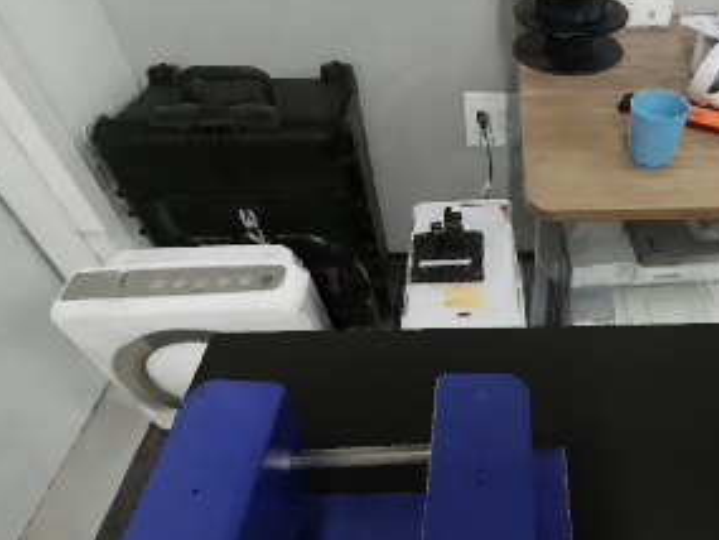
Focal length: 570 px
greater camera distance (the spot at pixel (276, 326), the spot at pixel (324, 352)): spot at pixel (276, 326)
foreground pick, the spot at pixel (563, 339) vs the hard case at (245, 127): spot at pixel (563, 339)
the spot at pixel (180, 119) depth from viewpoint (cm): 121.3
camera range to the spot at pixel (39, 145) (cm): 119.5
